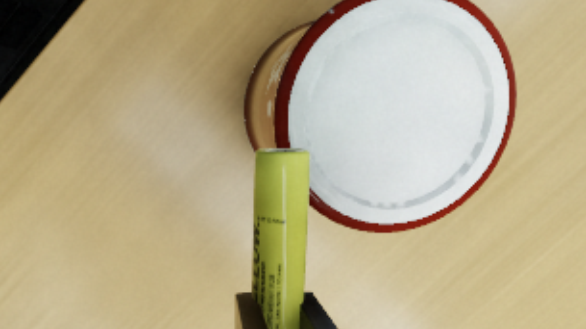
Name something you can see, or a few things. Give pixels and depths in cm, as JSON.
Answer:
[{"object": "yellow marker", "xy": [275, 249], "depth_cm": 14.9}]

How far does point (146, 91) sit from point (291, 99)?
0.359 ft

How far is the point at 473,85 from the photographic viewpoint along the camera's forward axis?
19.9 cm

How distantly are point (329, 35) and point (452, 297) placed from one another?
208 mm

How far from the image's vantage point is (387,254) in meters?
0.304

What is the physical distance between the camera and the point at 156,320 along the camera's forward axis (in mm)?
274

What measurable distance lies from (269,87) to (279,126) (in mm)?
42

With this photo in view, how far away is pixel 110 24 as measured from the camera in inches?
9.67

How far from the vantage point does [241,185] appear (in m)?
0.275

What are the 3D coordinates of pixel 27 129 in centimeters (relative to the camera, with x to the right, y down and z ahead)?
(-14.8, -2.0, 24.1)

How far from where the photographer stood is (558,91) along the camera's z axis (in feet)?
1.024

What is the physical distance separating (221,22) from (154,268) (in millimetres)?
145

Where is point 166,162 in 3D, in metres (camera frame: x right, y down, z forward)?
(-0.074, -0.001, 0.263)

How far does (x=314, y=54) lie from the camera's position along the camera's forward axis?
7.09 inches

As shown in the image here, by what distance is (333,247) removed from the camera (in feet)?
0.966

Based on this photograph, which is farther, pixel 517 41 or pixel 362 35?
pixel 517 41
